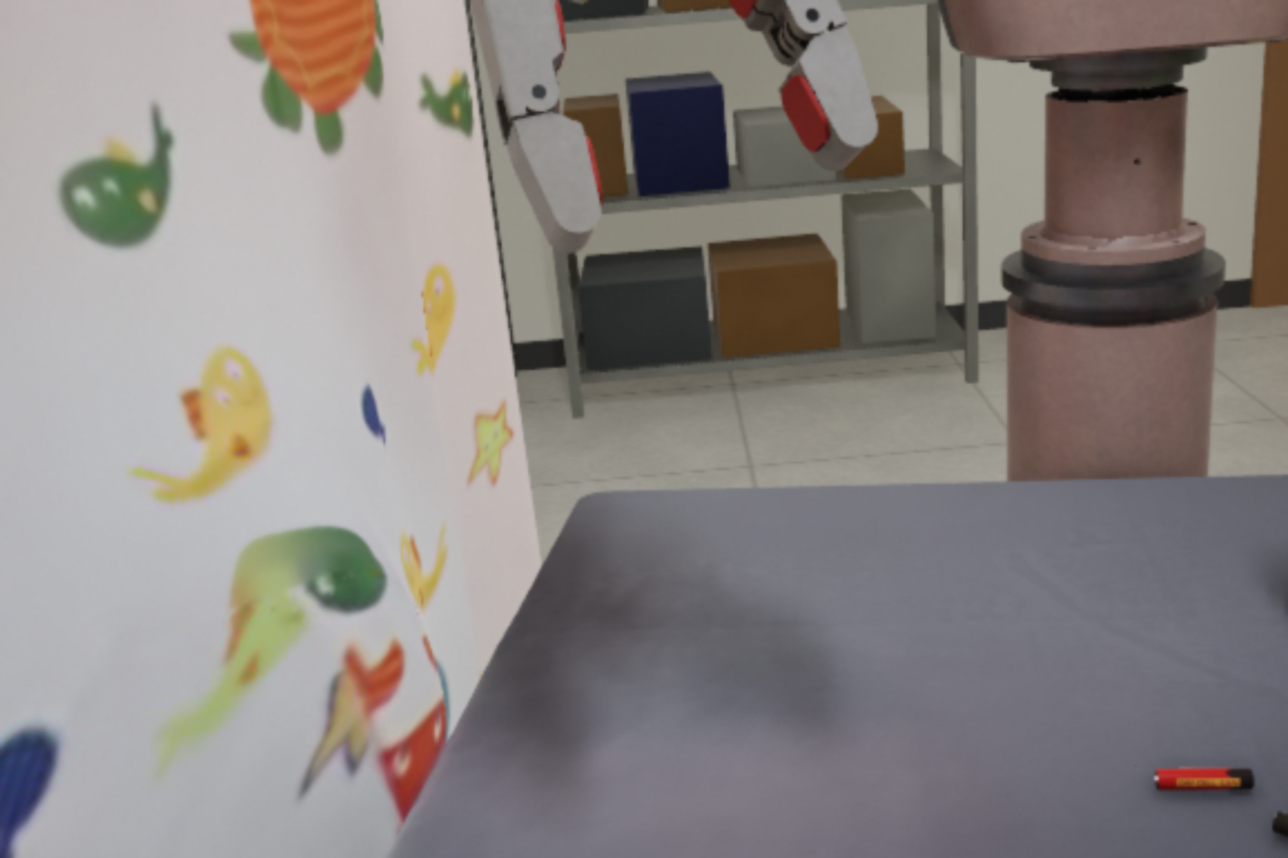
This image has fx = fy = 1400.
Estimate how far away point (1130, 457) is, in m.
1.045
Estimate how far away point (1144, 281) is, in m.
1.009
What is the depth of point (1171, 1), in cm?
91.7
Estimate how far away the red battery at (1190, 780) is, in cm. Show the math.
Actual size ≈ 4.6 cm
Edges: (1154, 780), (1254, 780)
Apparent size = 1254 − 1154 = 100 px
Depth = focal length × actual size ÷ apparent size = 1400 × 4.6 ÷ 100 = 64.4 cm
